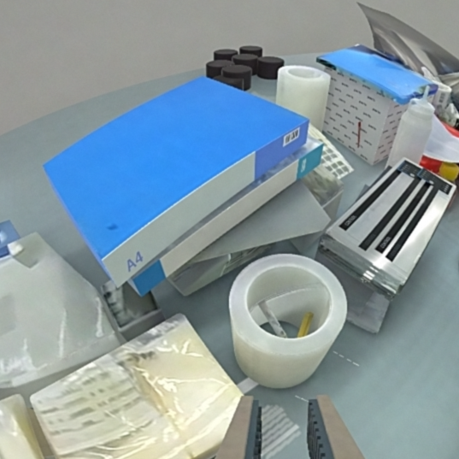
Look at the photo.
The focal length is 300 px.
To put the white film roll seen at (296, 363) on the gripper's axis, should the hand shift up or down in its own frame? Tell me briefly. The gripper should go down.
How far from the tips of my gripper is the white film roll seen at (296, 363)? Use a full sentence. Measured from the fingertips, the white film roll seen at (296, 363) is 0.172 meters away.
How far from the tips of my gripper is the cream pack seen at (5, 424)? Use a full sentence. Measured from the fingertips, the cream pack seen at (5, 424) is 0.280 meters away.
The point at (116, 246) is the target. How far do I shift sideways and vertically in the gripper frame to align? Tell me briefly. Move 0.121 meters to the left and 0.062 meters up.
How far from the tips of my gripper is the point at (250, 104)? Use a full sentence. Measured from the fingertips, the point at (250, 104) is 0.386 meters away.
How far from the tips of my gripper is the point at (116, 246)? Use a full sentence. Measured from the fingertips, the point at (116, 246) is 0.173 meters away.
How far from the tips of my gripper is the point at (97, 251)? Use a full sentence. Measured from the fingertips, the point at (97, 251) is 0.179 meters away.
